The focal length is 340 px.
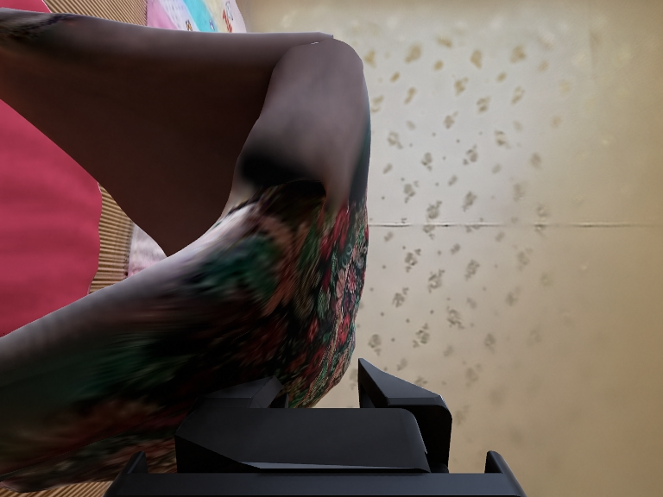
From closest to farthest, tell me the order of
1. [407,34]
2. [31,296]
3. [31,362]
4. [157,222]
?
[31,362] → [157,222] → [31,296] → [407,34]

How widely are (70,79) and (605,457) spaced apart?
1929mm

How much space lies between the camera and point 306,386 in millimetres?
188

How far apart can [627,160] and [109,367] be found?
1946mm

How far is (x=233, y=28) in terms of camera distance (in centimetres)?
128.4

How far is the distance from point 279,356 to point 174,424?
45 mm

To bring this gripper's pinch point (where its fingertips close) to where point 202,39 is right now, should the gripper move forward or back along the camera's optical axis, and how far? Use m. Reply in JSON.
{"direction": "forward", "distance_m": 0.029}

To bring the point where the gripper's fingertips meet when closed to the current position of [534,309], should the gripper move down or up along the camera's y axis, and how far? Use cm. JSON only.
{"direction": "down", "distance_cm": 18.4}

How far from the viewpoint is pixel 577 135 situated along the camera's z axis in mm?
1466

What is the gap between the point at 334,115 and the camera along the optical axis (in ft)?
0.52

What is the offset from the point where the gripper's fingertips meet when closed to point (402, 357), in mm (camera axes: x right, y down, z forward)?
(291, 375, 1193)

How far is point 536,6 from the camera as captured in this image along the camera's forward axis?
1.51m

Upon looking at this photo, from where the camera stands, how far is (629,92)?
1.49m

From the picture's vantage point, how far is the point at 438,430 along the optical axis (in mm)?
108

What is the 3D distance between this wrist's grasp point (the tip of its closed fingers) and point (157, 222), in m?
0.29

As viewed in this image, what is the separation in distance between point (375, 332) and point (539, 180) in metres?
0.95

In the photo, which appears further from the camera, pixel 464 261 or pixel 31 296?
pixel 464 261

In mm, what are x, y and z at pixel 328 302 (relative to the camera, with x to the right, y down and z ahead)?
(-1, 26, 164)

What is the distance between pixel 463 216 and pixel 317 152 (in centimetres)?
141.2

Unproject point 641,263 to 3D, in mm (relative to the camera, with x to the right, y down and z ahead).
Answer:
(1289, 63, 1421)

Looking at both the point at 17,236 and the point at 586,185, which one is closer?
the point at 17,236

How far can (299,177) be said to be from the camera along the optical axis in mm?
125

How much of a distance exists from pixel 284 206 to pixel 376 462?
76mm

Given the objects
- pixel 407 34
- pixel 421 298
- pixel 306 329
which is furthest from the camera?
pixel 407 34

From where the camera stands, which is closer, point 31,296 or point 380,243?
point 31,296

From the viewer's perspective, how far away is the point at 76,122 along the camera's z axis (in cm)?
24.8

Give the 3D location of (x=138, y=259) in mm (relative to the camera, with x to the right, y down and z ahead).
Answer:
(-400, 22, 709)
